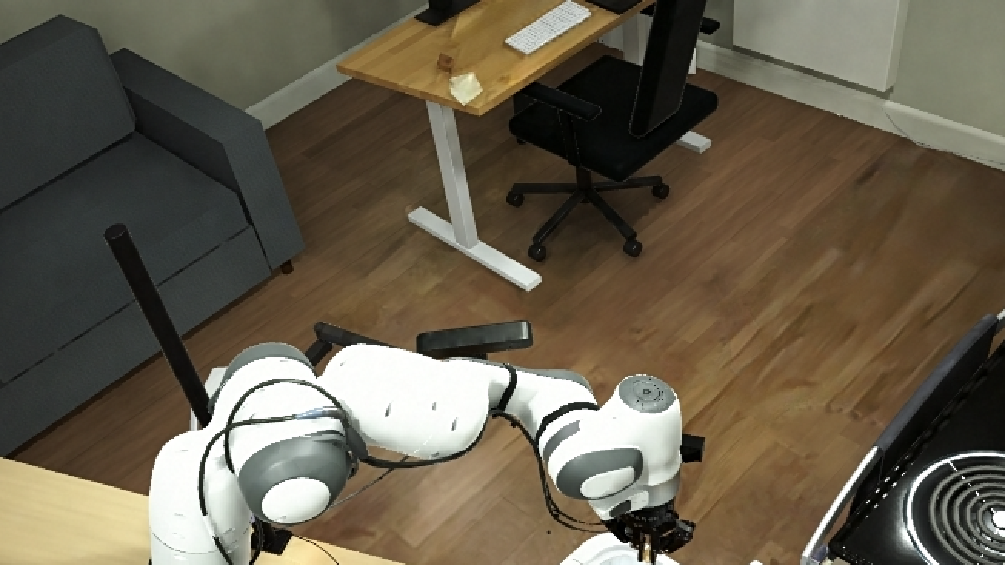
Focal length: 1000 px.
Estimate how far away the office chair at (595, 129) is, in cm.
297.8
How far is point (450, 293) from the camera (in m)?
3.276
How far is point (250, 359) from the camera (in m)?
1.084
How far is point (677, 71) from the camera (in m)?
2.733
